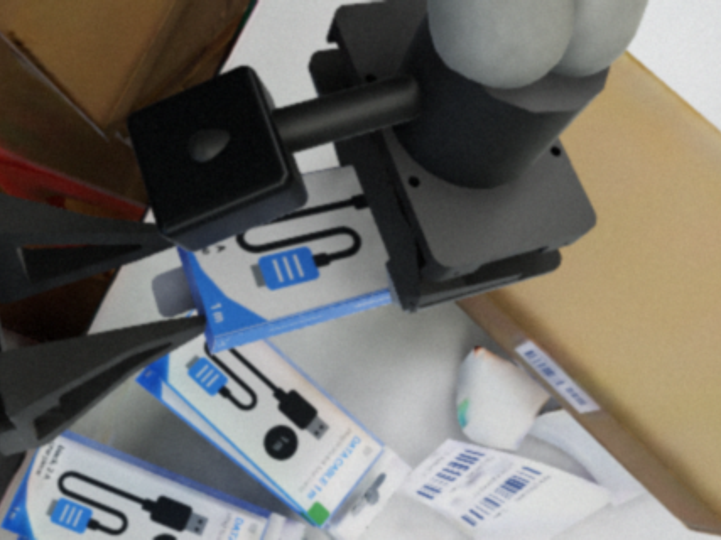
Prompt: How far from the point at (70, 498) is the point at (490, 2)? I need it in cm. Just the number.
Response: 41.6

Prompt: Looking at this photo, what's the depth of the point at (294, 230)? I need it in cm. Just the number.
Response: 31.2

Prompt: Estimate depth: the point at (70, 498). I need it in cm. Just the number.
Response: 46.8

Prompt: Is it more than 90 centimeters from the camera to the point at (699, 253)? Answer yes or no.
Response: no

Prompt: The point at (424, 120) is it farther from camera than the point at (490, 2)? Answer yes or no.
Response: yes

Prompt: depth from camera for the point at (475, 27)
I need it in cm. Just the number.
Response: 18.6

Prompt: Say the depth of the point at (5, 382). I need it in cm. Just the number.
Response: 23.8

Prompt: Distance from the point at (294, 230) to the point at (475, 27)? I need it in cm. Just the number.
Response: 14.6

